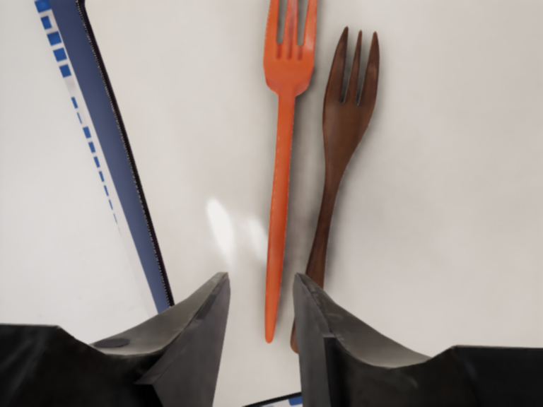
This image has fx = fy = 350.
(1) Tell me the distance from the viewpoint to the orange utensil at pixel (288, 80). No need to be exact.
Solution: The distance from the camera to the orange utensil at pixel (288, 80) comes out to 16 centimeters.
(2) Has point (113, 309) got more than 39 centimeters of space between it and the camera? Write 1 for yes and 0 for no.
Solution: 0
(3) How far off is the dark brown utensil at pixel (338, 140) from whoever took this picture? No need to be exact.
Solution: As far as I can tell, the dark brown utensil at pixel (338, 140) is 16 centimeters from the camera.
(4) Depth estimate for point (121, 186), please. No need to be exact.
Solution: Point (121, 186) lies at roughly 19 centimeters from the camera.
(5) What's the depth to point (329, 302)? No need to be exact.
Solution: Point (329, 302) is at a depth of 11 centimeters.
